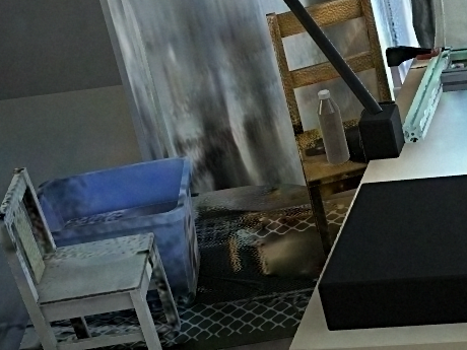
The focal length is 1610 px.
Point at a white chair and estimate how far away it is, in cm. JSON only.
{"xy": [99, 281], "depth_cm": 399.5}
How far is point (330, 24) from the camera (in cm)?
443.7
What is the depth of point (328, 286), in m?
2.635
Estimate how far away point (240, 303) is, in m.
4.353
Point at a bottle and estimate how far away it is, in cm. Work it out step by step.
Location: (335, 150)
Edge pixels: (323, 90), (340, 164)
Size in the image = √((340 − 323)² + (164 − 90)²) = 76 px
True size ≈ 20.7 cm
Distance from the camera = focal length × true size / size in the image = 1610 × 20.7 / 76 = 438.5 cm
